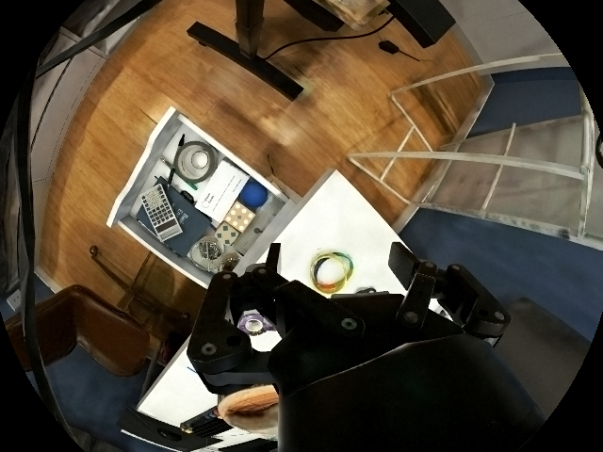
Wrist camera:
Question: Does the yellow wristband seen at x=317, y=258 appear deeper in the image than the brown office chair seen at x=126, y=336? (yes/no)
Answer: No

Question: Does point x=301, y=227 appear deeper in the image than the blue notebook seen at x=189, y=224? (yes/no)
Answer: No

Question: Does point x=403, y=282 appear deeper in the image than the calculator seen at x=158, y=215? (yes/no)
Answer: No

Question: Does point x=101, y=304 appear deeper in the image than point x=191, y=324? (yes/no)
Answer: No

